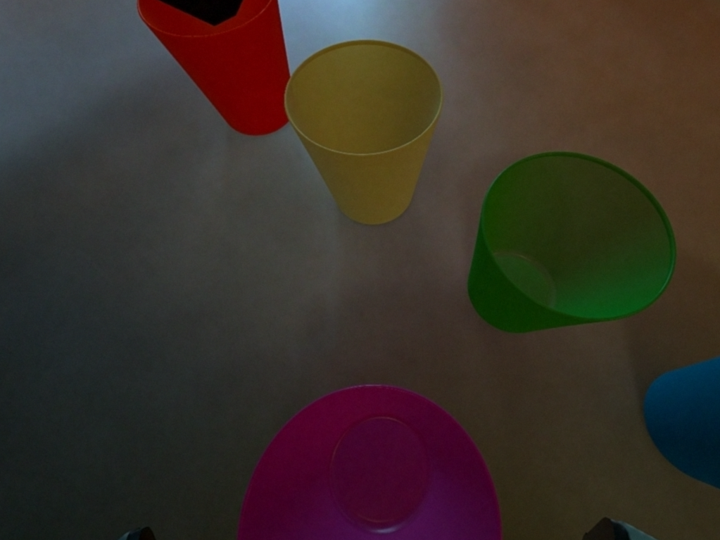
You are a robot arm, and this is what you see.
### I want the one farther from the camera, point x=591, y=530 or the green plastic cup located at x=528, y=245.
green plastic cup located at x=528, y=245

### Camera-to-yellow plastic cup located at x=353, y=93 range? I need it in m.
0.203

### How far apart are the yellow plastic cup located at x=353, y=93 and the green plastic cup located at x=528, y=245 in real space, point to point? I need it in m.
0.146

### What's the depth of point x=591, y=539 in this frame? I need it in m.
0.069

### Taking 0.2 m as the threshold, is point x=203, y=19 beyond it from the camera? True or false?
False

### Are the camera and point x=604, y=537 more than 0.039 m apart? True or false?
True

